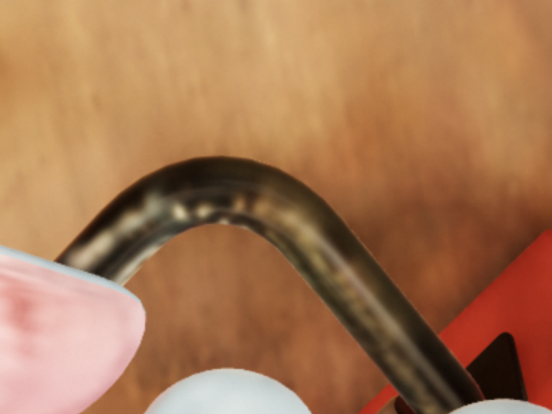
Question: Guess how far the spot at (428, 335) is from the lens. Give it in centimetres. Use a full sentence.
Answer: The camera is separated from the spot at (428, 335) by 27.5 centimeters.

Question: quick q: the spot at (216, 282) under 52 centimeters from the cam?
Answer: Yes.

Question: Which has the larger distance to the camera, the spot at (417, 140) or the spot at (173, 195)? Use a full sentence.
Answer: Comparing how far the spot at (417, 140) and the spot at (173, 195) are from the camera, the farther is the spot at (417, 140).

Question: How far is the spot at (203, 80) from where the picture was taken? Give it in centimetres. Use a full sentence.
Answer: From the viewpoint of this photo, the spot at (203, 80) is 29.7 centimeters away.

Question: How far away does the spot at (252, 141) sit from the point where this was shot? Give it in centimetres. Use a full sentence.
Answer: The depth of the spot at (252, 141) is 30.2 centimeters.

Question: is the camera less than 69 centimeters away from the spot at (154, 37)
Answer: Yes.

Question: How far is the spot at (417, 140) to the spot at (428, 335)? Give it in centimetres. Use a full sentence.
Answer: The Euclidean distance from the spot at (417, 140) to the spot at (428, 335) measures 3.9 centimeters.

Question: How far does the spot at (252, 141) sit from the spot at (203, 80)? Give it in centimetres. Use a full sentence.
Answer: Between the spot at (203, 80) and the spot at (252, 141), the distance is 1.2 centimeters.

